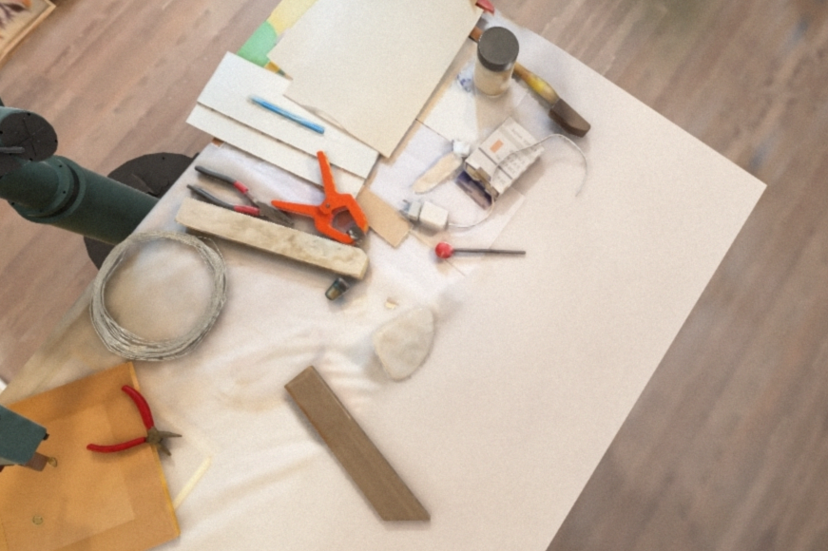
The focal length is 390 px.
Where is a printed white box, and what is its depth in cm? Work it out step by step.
Pixel: (474, 190)
Edge pixels: (467, 194), (524, 130)
Size in the image = √((524 − 467)² + (194 − 130)²) = 86 px
Physical size ≈ 14.2 cm
Distance from the camera = focal length × physical size / size in the image = 390 × 14.2 / 86 = 64.4 cm
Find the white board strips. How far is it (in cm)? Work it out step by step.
Pixel: (262, 85)
Edge pixels: (212, 76), (378, 155)
Size in the image = √((378 − 212)² + (155 − 76)²) = 184 px
Physical size ≈ 31.4 cm
Distance from the camera = focal length × physical size / size in the image = 390 × 31.4 / 184 = 66.6 cm
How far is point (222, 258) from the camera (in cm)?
62.1
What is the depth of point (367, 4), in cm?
68.2
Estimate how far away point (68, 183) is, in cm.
84.9
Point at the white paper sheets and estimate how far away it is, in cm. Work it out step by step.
Pixel: (366, 95)
Edge pixels: (336, 21), (435, 87)
Size in the image = √((435 − 336)² + (87 − 21)²) = 119 px
Physical size ≈ 21.0 cm
Distance from the camera = focal length × physical size / size in the image = 390 × 21.0 / 119 = 68.8 cm
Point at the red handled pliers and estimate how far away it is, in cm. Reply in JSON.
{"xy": [155, 433], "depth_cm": 57.8}
